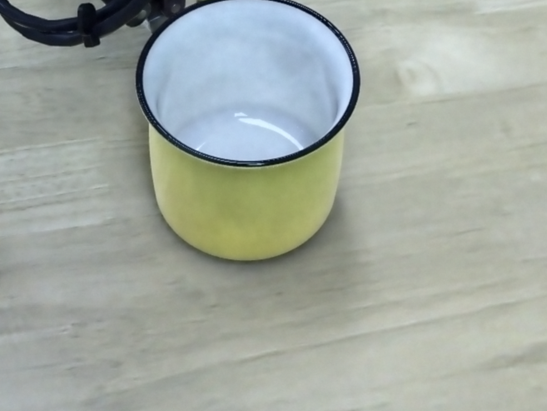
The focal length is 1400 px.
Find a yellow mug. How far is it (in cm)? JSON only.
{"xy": [291, 82], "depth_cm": 65.6}
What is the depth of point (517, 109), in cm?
69.9
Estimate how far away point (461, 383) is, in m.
0.600
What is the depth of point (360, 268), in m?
0.637
